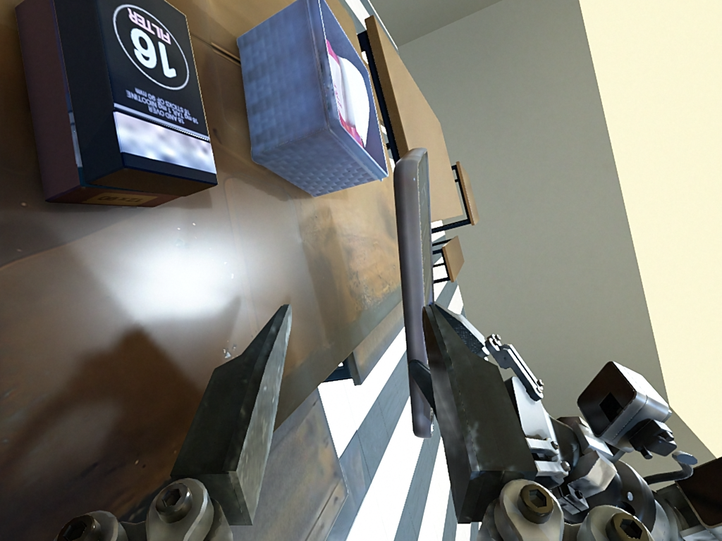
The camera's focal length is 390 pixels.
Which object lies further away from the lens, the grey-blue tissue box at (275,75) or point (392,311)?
Point (392,311).
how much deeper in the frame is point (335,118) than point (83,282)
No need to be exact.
Around 0.12 m.
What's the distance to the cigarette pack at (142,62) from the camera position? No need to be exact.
Around 0.17 m.
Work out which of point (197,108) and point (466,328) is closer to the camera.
Point (197,108).
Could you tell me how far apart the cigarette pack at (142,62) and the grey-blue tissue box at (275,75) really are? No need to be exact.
Around 0.17 m.
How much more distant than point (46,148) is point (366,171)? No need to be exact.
Around 0.21 m.
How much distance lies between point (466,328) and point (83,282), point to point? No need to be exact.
Around 0.24 m.
